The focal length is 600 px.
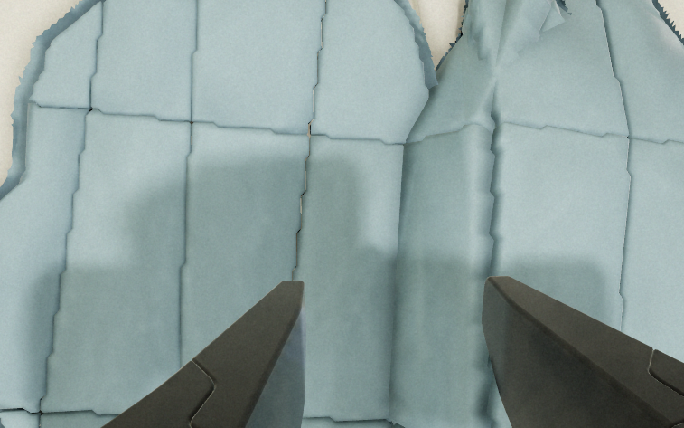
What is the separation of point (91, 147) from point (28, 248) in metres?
0.046

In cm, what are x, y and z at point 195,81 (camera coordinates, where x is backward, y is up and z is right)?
(-25.5, 5.6, -6.2)

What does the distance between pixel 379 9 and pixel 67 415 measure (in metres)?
0.213

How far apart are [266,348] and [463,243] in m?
0.157

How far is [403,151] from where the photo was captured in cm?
26.6

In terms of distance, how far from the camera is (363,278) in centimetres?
25.9

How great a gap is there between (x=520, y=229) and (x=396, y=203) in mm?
62

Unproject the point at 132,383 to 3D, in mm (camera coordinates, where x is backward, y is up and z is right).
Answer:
(-240, -67, -83)

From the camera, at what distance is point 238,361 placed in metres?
0.075

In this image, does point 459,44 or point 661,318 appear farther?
point 459,44

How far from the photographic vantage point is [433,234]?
0.241 meters

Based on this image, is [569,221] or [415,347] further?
[415,347]

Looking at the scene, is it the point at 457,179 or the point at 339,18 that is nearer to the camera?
the point at 457,179

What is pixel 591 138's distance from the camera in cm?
22.5

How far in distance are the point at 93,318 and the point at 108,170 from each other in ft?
0.195

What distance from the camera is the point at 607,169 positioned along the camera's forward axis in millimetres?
224

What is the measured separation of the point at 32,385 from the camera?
0.232 meters

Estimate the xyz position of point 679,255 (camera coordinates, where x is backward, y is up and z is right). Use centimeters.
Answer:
(-22.2, -1.5, 12.4)

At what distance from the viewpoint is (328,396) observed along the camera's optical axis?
25.3cm

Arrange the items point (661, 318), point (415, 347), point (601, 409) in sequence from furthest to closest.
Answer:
point (415, 347) > point (661, 318) > point (601, 409)

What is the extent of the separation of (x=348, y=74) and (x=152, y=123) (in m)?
0.087

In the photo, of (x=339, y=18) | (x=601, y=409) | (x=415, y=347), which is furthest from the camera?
(x=339, y=18)

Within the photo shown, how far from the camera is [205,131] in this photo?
0.833 ft
